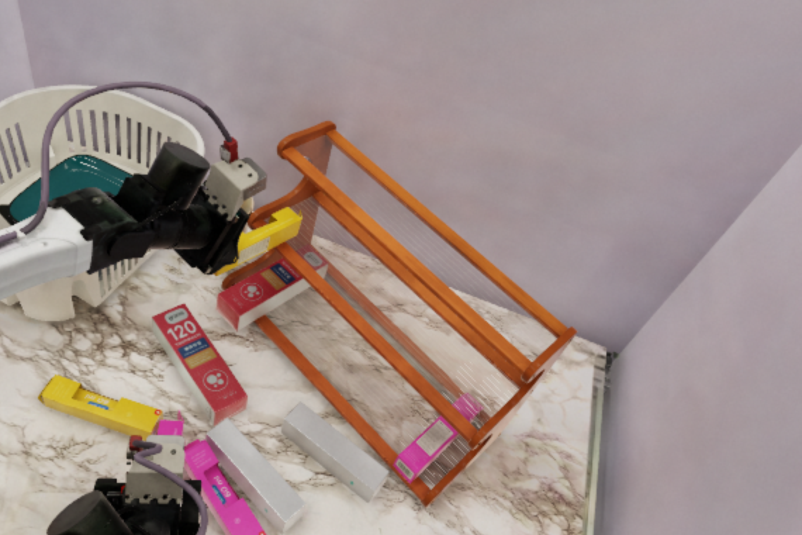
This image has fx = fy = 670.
(1) Quick one: depth of the silver toothpaste box at x=265, y=480? Give it in centimetres.
Solution: 91.7 centimeters.
(2) What does the red toothpaste box at x=224, y=403 measure lengthwise? Give it in centimetres.
Solution: 20.3 centimeters.
(3) Can you tell how far the pink toothpaste box at x=245, y=523 is from the camera? Give it in centimetres.
Solution: 88.4 centimeters.
(4) What's the minimum gripper opening that fits around the red toothpaste box at x=224, y=403? Give it in centimetres.
Solution: 6.7 centimeters.
